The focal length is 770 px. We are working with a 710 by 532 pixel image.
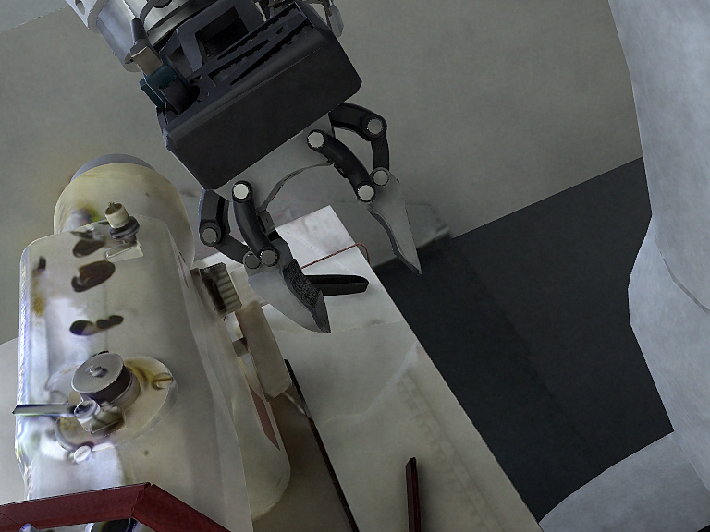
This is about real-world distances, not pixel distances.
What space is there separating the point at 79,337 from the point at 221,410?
3.70 inches

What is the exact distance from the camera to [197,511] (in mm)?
314

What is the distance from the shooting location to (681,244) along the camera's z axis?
34.0 cm

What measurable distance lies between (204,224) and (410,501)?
28.0cm

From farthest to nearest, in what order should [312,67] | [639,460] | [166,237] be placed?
[639,460], [166,237], [312,67]

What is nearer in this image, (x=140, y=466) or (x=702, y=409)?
(x=140, y=466)

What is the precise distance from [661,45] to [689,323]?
0.463 ft

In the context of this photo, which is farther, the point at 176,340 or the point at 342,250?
the point at 342,250

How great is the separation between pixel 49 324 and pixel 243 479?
5.91 inches

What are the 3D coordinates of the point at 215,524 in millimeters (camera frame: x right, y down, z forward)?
(-57, 106, 315)

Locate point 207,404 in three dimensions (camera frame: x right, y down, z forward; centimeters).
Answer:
(-7.5, 7.0, 39.2)

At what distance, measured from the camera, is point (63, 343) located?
431 millimetres

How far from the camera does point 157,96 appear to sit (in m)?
0.265

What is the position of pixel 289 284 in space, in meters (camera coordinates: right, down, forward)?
(-0.030, 0.008, 0.354)

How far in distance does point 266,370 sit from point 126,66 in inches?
11.88

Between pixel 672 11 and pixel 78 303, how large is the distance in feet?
1.164

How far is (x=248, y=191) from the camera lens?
0.353 m

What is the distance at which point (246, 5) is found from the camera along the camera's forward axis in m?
0.299

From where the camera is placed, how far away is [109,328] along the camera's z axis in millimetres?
434

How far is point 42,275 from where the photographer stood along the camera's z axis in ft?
1.614

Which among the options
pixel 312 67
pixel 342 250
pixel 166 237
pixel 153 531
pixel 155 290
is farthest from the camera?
pixel 342 250

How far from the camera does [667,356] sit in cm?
38.9

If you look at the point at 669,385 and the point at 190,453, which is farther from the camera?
the point at 669,385
